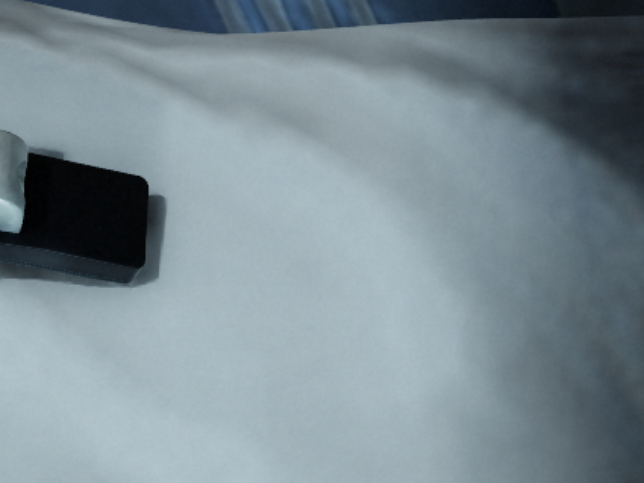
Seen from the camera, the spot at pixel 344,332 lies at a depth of 39.0 cm.
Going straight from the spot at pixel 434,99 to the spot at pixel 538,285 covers 5.5 cm.
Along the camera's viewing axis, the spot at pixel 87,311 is 38.9 cm out.
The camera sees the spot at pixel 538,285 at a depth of 39.5 cm.
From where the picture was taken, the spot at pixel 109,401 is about 38.0 cm away.
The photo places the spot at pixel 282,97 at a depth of 42.6 cm.
